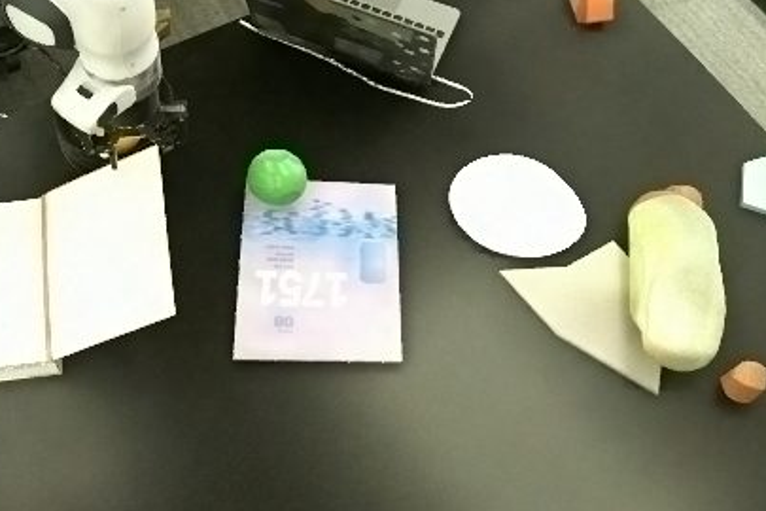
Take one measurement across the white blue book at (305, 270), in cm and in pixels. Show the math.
Physical span ~ 21.2 cm
Endpoints: (238, 268), (398, 275)
Span in pixels = sqrt((398 - 238)**2 + (275 - 268)**2) = 160 px
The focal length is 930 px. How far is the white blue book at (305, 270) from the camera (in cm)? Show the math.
Depth = focal length * physical span / span in pixels = 930 * 21.2 / 160 = 123.2 cm
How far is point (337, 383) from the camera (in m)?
1.16
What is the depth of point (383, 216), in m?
1.28
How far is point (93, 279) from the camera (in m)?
1.08
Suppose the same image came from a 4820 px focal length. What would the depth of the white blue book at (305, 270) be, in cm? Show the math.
Depth = focal length * physical span / span in pixels = 4820 * 21.2 / 160 = 638.6 cm
